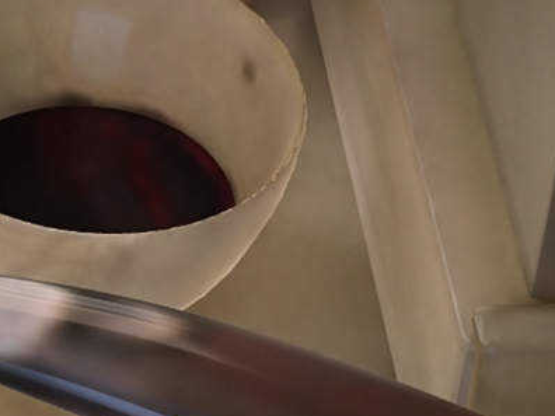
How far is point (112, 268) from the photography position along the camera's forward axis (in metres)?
0.919

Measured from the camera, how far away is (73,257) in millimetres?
916

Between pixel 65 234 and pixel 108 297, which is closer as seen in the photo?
pixel 108 297

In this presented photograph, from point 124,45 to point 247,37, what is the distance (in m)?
0.034

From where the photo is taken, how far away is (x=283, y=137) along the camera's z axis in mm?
959

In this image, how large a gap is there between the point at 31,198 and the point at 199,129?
43 millimetres

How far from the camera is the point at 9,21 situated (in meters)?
0.989

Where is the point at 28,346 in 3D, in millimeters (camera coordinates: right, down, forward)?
(-36, 20, 639)

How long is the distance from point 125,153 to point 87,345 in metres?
0.347

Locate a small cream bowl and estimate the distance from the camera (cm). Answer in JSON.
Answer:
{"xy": [20, 143], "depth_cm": 98.6}

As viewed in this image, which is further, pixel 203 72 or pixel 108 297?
pixel 203 72

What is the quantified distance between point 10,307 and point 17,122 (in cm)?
35.1

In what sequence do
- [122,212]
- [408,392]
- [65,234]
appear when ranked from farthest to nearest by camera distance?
[122,212]
[65,234]
[408,392]

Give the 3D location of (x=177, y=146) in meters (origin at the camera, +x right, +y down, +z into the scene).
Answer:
(-0.022, -0.014, 0.987)

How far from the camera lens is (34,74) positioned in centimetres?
99.6

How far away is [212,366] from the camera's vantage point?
63.8 cm

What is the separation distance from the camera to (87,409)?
2.095 ft

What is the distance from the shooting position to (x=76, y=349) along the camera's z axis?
638mm
